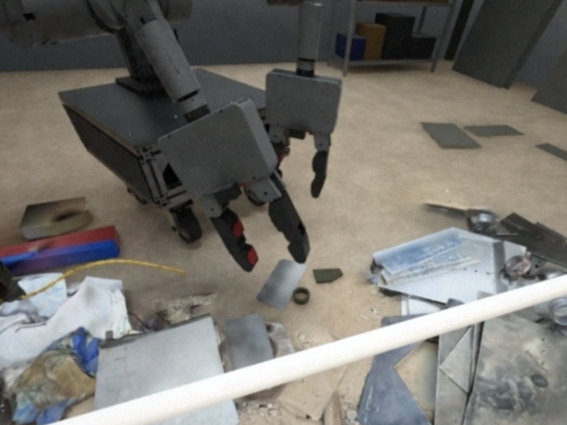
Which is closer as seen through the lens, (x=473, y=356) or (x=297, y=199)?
(x=473, y=356)

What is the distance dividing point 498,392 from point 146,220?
47.43 inches

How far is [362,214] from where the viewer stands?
1.185 meters

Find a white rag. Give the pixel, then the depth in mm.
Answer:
[89, 317], 683 mm

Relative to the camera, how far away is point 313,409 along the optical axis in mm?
569

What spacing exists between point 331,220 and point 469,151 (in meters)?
1.100

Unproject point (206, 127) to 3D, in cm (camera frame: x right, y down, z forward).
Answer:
(-11.2, -11.9, 48.0)

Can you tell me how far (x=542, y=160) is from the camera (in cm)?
159.0

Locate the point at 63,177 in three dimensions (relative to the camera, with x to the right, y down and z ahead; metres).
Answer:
(-0.989, -0.122, 1.422)

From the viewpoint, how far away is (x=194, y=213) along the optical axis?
0.996 m

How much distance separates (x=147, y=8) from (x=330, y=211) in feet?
2.926

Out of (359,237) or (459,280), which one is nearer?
(459,280)

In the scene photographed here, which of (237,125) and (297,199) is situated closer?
(237,125)

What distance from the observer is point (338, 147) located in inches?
67.12

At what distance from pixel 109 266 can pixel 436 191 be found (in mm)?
1369

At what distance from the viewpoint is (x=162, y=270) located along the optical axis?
0.937 meters

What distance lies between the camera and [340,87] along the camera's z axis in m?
0.691

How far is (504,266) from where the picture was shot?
0.740m
